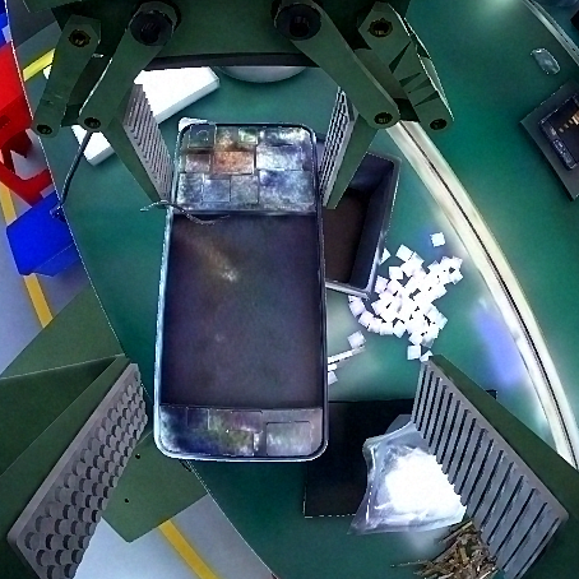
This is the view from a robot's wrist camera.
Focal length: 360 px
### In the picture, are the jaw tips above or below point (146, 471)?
Above.

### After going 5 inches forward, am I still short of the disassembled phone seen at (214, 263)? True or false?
False.

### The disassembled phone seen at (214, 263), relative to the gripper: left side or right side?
Left.

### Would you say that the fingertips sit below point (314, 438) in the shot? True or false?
False.

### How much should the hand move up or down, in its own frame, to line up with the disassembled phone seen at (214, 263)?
Up: 1.0 inches.

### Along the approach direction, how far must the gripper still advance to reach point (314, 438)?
0.8 inches.

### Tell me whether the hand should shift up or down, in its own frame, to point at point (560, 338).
Down.

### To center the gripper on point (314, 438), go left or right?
Right.

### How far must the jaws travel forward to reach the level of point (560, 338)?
7.3 inches.

